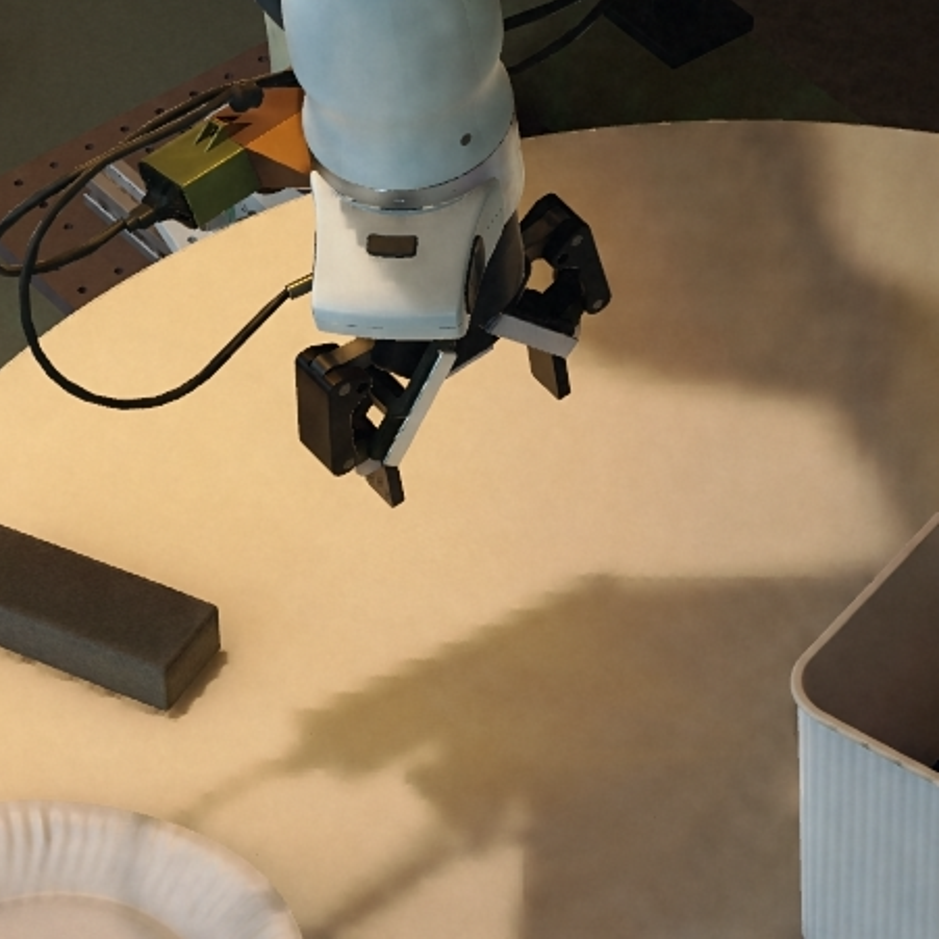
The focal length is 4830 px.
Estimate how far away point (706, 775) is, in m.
2.195
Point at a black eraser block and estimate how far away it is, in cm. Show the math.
Pixel: (144, 615)
Edges: (59, 670), (101, 562)
Size in pixels = √((101 - 59)² + (670 - 562)²) = 116 px
True size ≈ 5.5 cm
Depth = focal length · true size / size in pixels = 4830 · 5.5 / 116 = 229.0 cm
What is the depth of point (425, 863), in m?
2.163
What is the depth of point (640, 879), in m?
2.150
